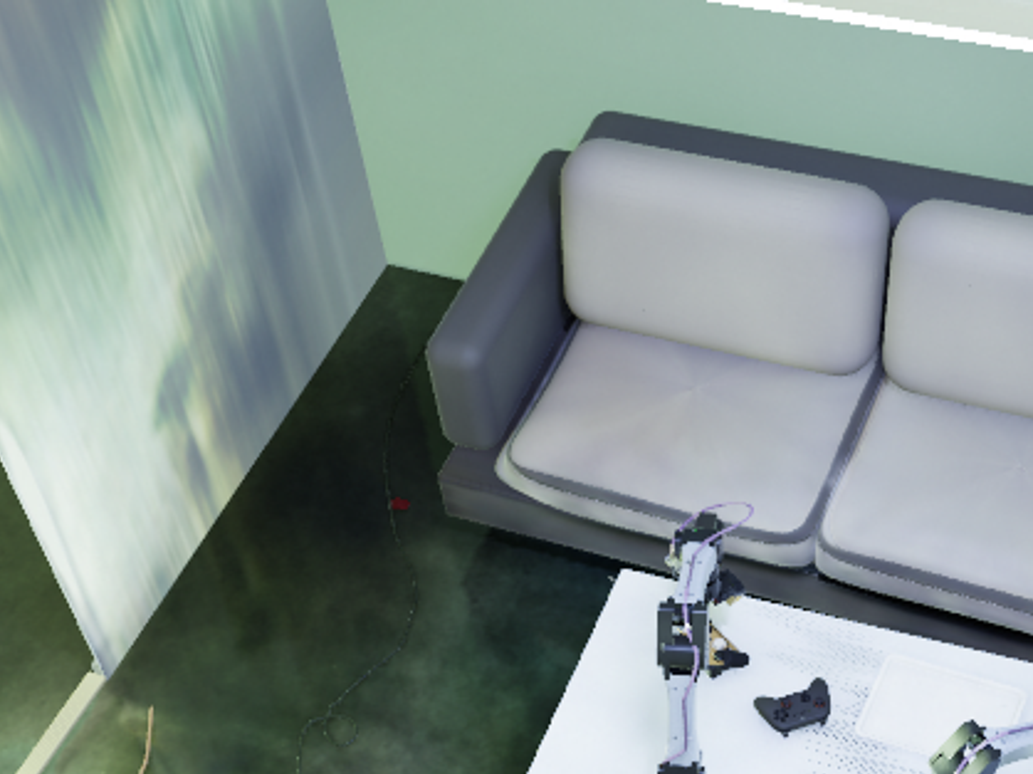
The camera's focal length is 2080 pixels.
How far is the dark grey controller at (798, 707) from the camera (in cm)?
410.0
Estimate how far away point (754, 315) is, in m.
4.682
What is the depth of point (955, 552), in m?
4.426
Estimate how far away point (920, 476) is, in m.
4.553
